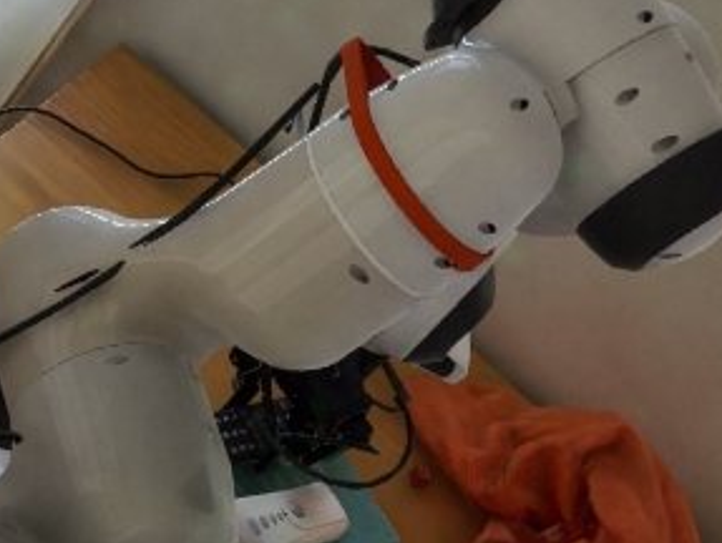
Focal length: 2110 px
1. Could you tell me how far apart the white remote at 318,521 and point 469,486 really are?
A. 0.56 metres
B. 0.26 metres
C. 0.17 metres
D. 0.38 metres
B.
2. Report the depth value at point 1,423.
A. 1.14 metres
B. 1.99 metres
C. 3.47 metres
B.
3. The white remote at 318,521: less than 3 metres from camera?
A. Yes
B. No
A.
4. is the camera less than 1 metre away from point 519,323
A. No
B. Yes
A.
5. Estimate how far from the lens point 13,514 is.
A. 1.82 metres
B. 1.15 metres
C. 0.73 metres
B.
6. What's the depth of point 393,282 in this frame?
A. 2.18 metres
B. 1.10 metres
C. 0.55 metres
B.
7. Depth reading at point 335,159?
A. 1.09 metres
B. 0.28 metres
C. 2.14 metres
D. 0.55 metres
A.
